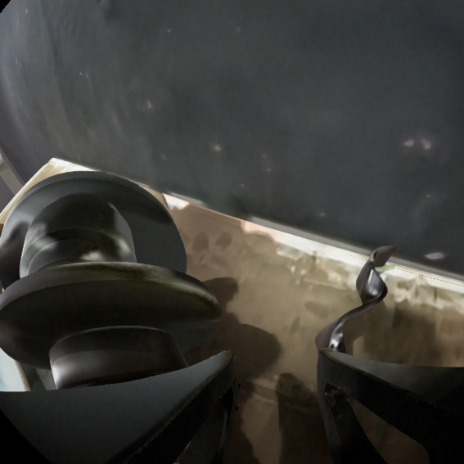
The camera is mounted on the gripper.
forward reach from the jaw tips to the surface at x=169, y=259 = 37 millimeters
the twisted dark metal strip at x=373, y=289 approach depth from the fingertips = 44 millimeters
the surface at x=145, y=215 camera depth = 89 millimeters
forward fingertip travel left to the surface at x=146, y=232 = 25 millimeters
the twisted dark metal strip at x=373, y=289 left or right of hand = Right
